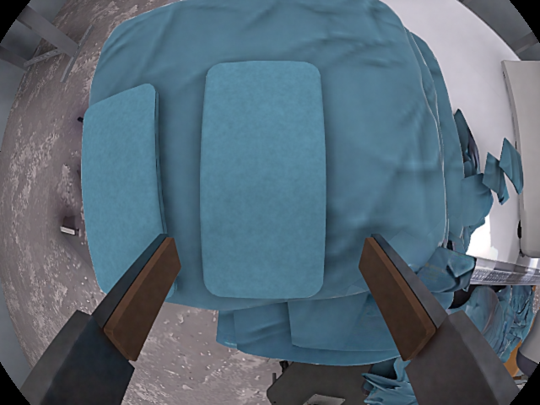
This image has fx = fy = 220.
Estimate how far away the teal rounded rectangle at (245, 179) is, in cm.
10.0
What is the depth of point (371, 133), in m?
0.103
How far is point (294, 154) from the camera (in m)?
0.094
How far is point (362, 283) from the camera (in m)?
0.107
